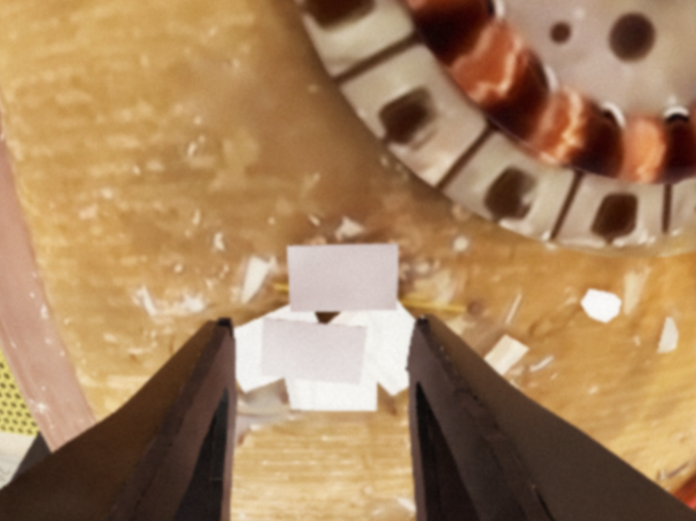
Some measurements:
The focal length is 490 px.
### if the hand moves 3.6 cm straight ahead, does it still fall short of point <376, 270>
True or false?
false

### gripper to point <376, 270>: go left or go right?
Easy: right.

